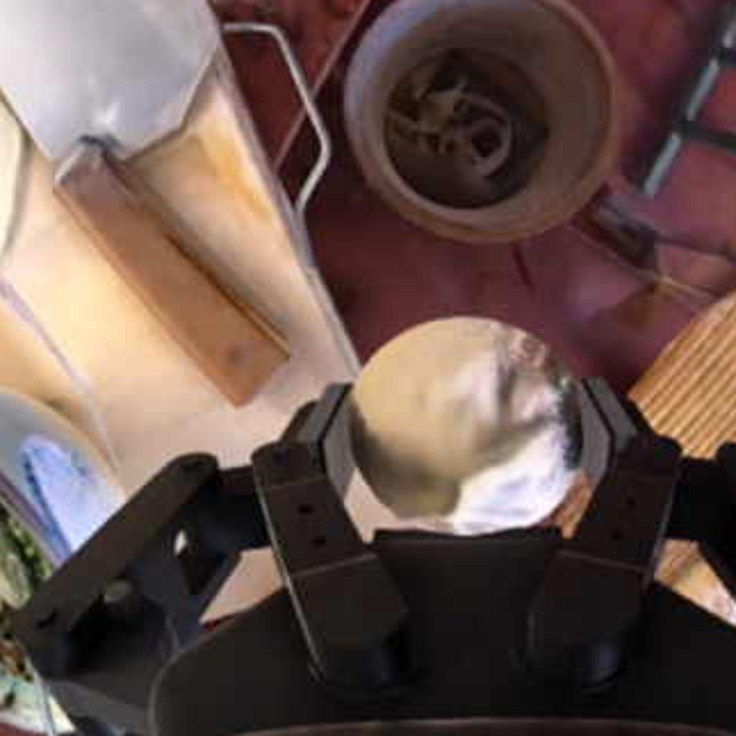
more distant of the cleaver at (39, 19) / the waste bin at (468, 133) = waste bin
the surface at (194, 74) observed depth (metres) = 0.19
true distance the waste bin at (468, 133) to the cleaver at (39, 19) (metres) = 0.43
